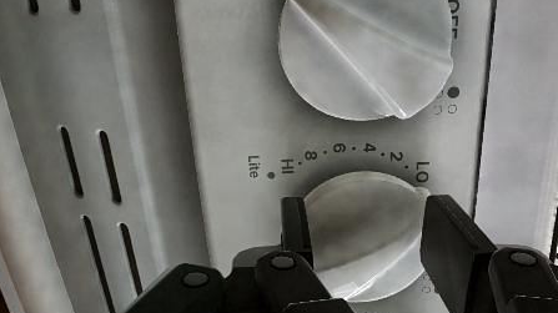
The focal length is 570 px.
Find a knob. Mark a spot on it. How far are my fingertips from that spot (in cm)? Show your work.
Where the fingertips would meet: pixel (361, 225), depth ~ 16.9 cm
Knob: pixel (341, 40), depth ~ 15.5 cm
Ahead = object depth - fingertip depth = 15.5 - 16.9 = -1.4 cm
Right of the fingertips ~ -0.9 cm
Down from the fingertips ~ -5.0 cm
Distance = sqrt(ahead**2 + right**2 + down**2) = sqrt((-1.4)**2 + (-0.9)**2 + (-5.0)**2) = 5.3 cm
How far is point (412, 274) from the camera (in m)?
0.20
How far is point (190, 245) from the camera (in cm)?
26.9
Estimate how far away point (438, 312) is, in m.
0.22
